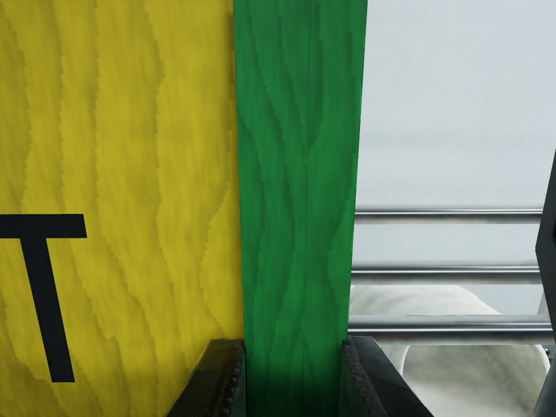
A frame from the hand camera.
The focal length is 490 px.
Figure out whether the spot at pixel column 299, row 173 or the spot at pixel column 19, row 393 is nearer the camera.
Answer: the spot at pixel column 299, row 173
What's the distance from my viewpoint to the spot at pixel column 98, row 200? I need it in inches.
Answer: approximately 3.0 inches
How far back from the lens is the spot at pixel column 551, row 406? I need it in inches.
Answer: approximately 3.8 inches
What's the distance to the spot at pixel column 74, row 14 from the camera position? I need it in inches.
Answer: approximately 2.6 inches
